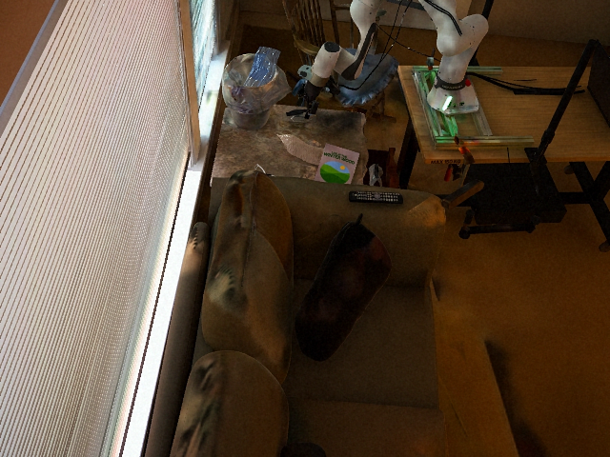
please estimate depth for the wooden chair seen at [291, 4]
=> 3.16 metres
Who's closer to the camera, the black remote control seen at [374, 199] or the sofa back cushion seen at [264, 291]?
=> the sofa back cushion
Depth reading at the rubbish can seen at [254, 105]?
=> 2.77 metres
